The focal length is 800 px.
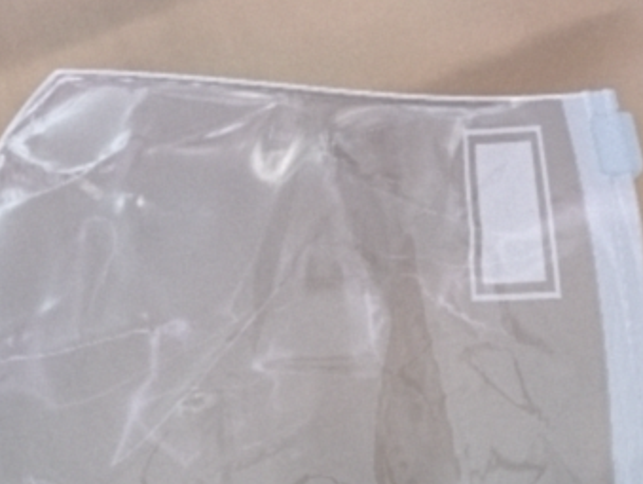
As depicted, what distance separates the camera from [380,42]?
0.679 ft

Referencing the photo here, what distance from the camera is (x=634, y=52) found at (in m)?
0.21

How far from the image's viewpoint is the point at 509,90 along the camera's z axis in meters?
0.21

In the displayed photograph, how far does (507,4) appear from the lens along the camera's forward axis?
0.21 m

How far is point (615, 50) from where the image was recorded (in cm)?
20.9

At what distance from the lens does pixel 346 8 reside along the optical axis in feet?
0.69

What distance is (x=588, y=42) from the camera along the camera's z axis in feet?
0.69
